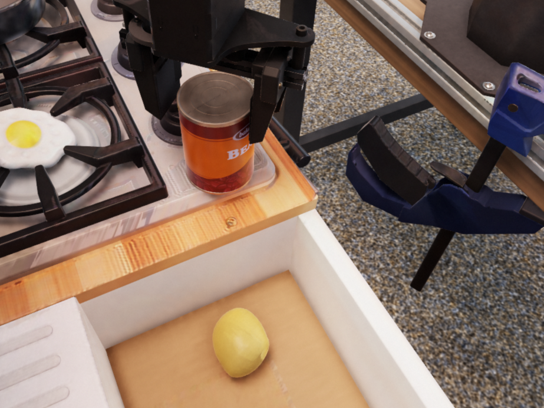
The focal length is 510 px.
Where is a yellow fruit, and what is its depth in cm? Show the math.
Pixel: (244, 331)
Edges: (225, 313), (253, 370)
Apparent size = sqrt((253 - 225)^2 + (370 - 313)^2) = 64 px
Actual size ≈ 4.2 cm
Depth = focal length * actual size / apparent size = 510 * 4.2 / 64 = 33.5 cm
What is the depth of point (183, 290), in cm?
34.7
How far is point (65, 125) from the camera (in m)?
0.34
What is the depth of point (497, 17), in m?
0.37
